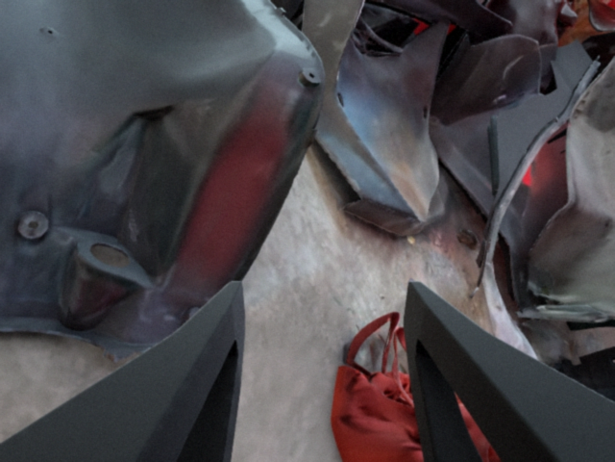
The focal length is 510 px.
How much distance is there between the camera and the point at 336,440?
1.686 ft

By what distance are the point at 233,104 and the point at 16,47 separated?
175mm

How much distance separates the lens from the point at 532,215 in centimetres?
88.5

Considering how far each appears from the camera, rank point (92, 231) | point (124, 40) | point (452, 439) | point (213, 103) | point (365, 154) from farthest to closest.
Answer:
point (365, 154), point (124, 40), point (92, 231), point (213, 103), point (452, 439)

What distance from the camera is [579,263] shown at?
85.2cm

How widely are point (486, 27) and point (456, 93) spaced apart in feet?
0.38

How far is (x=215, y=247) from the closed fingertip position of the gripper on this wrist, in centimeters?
27.0

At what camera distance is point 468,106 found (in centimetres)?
90.4

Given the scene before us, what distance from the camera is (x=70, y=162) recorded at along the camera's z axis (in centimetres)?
38.6

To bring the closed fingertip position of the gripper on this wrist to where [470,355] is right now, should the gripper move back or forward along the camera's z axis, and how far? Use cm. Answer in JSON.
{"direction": "back", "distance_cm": 4.6}

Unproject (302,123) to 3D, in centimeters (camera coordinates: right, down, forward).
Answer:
(-0.4, -7.9, 37.5)

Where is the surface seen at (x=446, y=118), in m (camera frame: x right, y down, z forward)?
(0.250, -0.202, 0.919)

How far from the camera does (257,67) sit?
364 millimetres

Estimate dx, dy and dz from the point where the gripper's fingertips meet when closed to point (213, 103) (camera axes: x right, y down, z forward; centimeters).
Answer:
(-7.3, -11.0, 24.4)

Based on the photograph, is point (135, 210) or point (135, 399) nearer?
point (135, 399)

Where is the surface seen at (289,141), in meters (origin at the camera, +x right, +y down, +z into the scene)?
(-0.013, -0.066, 0.376)

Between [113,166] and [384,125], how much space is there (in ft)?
1.51

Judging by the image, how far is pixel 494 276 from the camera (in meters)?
0.86

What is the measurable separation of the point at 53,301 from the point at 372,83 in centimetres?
54.1

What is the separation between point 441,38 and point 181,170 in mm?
625

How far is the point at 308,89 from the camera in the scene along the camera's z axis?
0.37 metres

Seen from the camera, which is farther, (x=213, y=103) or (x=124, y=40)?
(x=124, y=40)

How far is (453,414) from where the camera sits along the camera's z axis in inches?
4.25

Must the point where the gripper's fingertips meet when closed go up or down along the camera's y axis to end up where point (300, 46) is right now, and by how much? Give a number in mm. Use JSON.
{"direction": "up", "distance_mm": 159}

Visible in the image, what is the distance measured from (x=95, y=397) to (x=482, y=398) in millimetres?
56

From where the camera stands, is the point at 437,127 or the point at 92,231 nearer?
the point at 92,231

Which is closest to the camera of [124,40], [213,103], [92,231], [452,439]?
[452,439]
